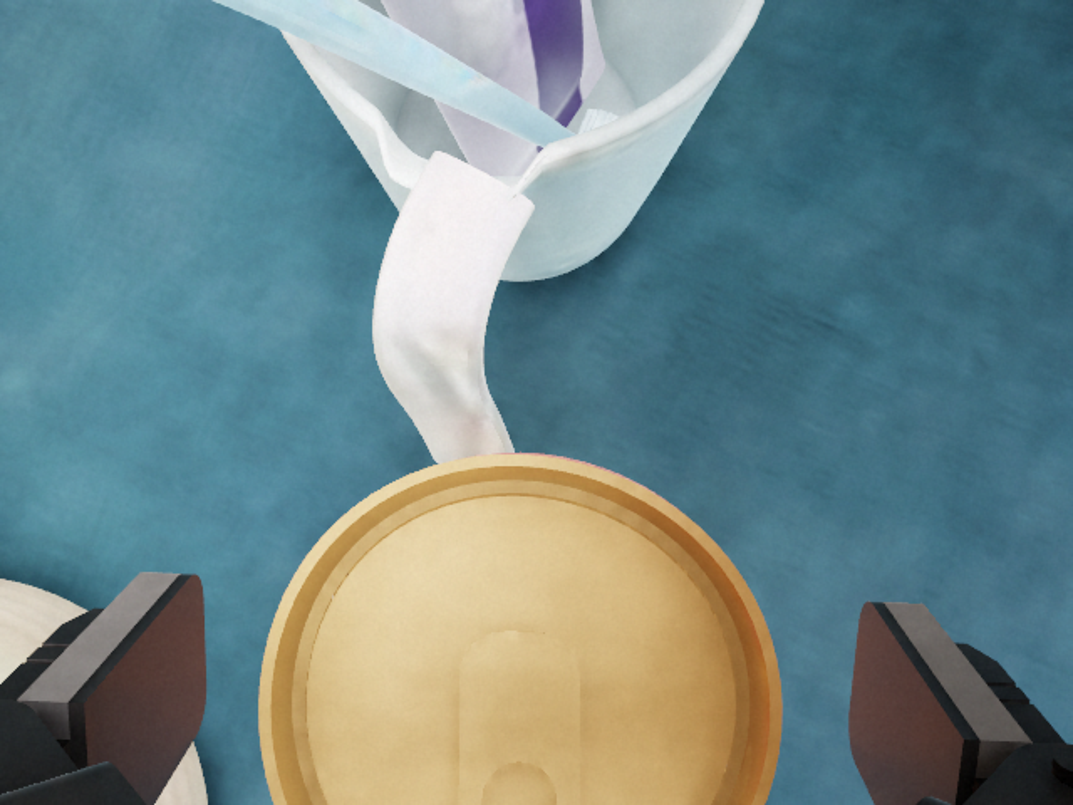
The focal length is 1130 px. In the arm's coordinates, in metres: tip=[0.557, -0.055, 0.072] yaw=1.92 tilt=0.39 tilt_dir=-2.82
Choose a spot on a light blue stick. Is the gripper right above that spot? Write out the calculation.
Light blue stick: pixel (438, 72)
Spot straight below the gripper: (529, 615)
Offset right in the image ≈ -0.018 m
Offset up in the image ≈ 0.083 m
Image right, in the arm's axes = (cos(yaw), sin(yaw)) = (cos(1.92), sin(1.92)) = (-0.342, 0.940)
Image up, in the arm's axes = (-sin(yaw), cos(yaw)) = (-0.940, -0.342)
Move = offset right × image right + offset up × image up = -0.018 × (-0.342, 0.940) + 0.083 × (-0.940, -0.342) = (-0.072, -0.045) m
New position = tip + move = (0.557, -0.055) + (-0.072, -0.045) = (0.485, -0.100) m
Length of the move = √((-0.072)² + (-0.045)²) = 0.085 m
Lined up (within 0.02 m)? 0.085 ≥ 0.02, so no
